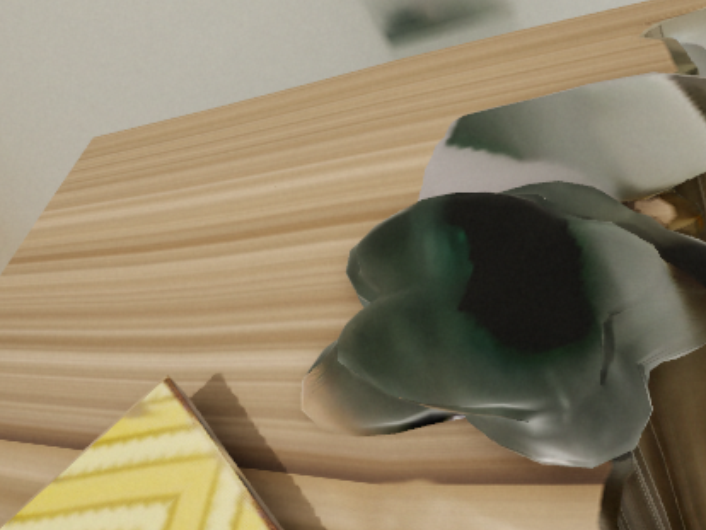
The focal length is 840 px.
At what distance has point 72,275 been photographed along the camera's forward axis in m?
0.756

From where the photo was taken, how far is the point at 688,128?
1.628 ft

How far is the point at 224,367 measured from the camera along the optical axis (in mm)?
561

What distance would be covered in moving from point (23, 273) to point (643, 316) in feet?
1.992

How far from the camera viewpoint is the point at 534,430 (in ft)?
1.286

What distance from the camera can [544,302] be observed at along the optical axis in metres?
0.421

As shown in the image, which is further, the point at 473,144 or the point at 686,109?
the point at 473,144

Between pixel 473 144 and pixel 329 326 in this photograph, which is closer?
pixel 329 326

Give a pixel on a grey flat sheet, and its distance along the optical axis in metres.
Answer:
(613, 133), 0.524 metres

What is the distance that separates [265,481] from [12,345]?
1.167 ft

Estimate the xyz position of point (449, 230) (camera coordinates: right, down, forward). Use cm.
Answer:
(5.7, -2.0, 49.7)

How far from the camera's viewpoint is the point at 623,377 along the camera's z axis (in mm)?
390

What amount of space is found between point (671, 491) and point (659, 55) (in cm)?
29.0

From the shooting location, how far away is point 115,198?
81.4 cm

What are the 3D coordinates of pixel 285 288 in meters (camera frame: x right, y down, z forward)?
(-0.046, 0.016, 0.578)

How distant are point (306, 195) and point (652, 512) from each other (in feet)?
1.117

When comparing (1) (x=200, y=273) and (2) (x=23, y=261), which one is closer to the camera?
(1) (x=200, y=273)

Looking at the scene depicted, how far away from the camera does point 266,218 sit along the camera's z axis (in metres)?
0.650
